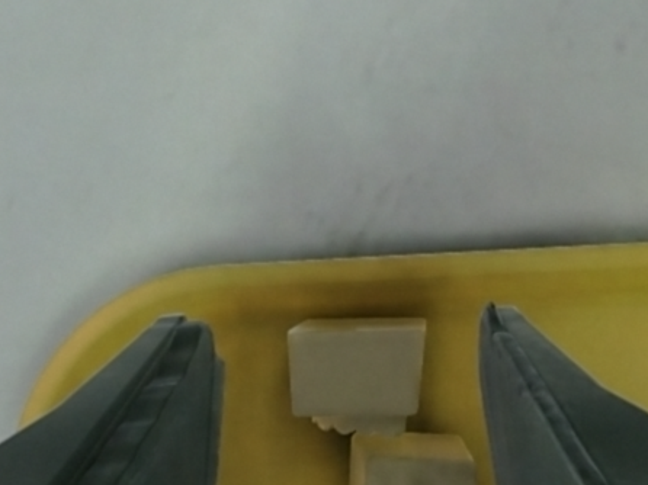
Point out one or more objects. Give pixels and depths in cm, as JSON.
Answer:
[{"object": "white square chocolate", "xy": [342, 356], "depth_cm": 15.7}]

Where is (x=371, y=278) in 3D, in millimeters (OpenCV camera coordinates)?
(8, 6, 167)

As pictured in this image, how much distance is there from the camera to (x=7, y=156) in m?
0.187

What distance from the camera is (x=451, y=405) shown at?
0.179 m

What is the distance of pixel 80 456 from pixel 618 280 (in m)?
0.104

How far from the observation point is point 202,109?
18.5 cm

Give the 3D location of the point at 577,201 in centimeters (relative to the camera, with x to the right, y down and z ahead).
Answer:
(4.6, -0.8, 18.1)

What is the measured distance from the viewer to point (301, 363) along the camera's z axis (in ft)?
0.516

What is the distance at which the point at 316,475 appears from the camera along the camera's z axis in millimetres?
181

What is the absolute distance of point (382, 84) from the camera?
18.3cm

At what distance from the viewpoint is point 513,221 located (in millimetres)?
181

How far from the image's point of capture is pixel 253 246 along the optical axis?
7.26 inches
